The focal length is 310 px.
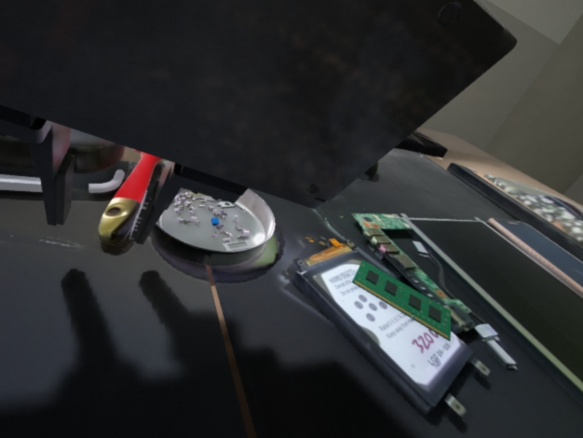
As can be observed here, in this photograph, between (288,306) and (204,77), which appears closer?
(204,77)

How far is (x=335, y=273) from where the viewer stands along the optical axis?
0.722ft

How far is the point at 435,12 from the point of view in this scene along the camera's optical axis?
6.3 cm

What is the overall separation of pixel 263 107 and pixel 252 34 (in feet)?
0.060

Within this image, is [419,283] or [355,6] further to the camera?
[419,283]

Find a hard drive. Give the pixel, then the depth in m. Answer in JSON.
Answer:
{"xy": [369, 324], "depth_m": 0.192}

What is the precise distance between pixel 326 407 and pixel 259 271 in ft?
0.290

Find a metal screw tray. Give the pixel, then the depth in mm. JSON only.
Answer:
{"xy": [167, 230], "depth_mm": 206}

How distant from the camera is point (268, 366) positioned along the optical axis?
15.9 cm

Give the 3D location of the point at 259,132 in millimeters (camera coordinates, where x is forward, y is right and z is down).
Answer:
(86, -9, -24)

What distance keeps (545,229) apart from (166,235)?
49.6cm

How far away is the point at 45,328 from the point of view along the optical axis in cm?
13.5

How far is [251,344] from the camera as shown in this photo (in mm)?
166

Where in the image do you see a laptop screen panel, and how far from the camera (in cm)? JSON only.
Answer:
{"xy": [566, 344], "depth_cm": 25.4}

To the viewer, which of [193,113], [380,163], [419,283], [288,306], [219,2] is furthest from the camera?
[380,163]

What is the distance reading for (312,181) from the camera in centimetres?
10.5

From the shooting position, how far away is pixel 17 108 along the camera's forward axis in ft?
0.244

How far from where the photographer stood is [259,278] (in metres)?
0.206

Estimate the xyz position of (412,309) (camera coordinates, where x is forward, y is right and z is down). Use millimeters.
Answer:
(214, 79, 60)

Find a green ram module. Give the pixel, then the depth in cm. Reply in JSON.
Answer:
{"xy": [370, 275], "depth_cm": 22.7}

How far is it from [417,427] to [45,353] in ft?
0.578
